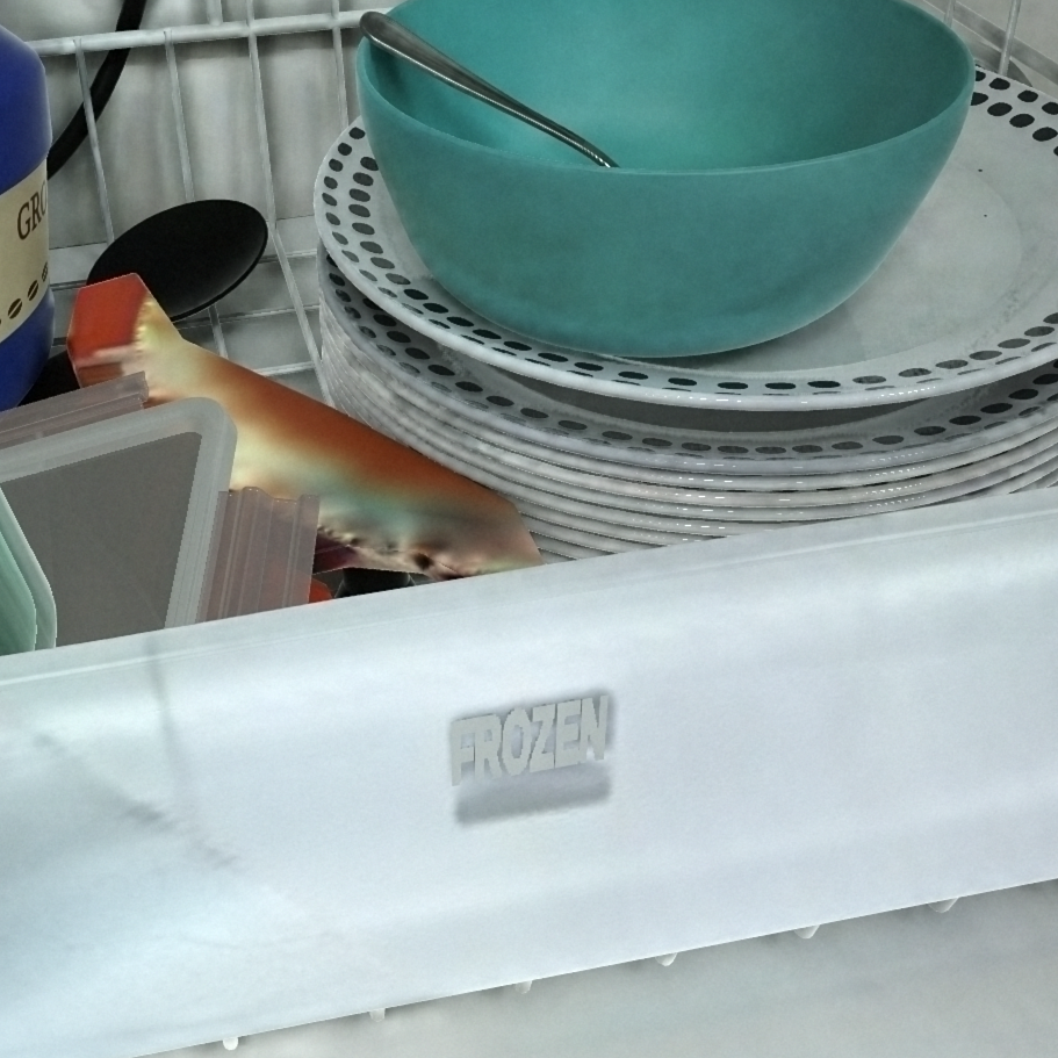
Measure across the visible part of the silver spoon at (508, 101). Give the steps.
True span ≈ 8.4 cm
Opposite edges: (360, 18), (610, 158)
Span in pixels = sqrt((610 - 360)^2 + (158 - 18)^2) = 287 px
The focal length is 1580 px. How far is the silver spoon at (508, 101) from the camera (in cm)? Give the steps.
Distance from the camera = focal length * true span / span in pixels = 1580 * 8.4 / 287 = 46.2 cm
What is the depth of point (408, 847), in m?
0.310
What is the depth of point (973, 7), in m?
0.714
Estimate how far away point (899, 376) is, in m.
0.419
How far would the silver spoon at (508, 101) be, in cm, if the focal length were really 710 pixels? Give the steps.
Distance from the camera = focal length * true span / span in pixels = 710 * 8.4 / 287 = 20.8 cm
